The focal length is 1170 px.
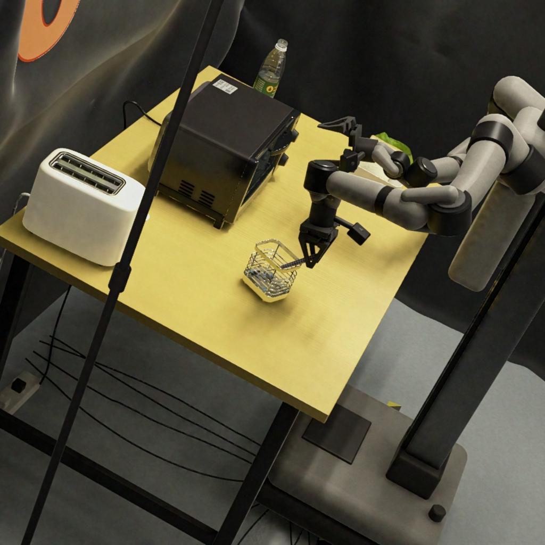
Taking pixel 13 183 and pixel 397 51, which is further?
pixel 397 51

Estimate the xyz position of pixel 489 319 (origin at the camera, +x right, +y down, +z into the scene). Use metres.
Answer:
(0.518, 0.112, 2.798)

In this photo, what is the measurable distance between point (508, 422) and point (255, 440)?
95.0 centimetres

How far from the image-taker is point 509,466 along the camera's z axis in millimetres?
3630

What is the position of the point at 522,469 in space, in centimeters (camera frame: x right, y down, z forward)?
(77.5, 61.0, 364.3)

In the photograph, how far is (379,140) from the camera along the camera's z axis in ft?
10.508

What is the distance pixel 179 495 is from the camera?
304.7 centimetres

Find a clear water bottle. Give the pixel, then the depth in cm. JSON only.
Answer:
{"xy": [270, 72], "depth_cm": 323.4}

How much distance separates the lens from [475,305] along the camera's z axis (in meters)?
4.100

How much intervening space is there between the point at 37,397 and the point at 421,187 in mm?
1176

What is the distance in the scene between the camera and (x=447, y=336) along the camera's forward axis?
4.086 m

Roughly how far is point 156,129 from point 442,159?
2.460 ft

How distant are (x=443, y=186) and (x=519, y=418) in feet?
5.799

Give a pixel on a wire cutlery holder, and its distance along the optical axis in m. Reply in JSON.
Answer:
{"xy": [261, 286], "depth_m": 2.607}

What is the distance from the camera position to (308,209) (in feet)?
9.882

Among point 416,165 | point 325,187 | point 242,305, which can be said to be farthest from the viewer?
point 416,165

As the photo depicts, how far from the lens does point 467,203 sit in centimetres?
227.3

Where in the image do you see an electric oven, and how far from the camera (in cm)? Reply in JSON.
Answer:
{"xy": [229, 161], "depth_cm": 270.0}

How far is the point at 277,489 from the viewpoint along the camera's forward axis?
3.032m

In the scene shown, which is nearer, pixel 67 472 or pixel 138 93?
pixel 67 472
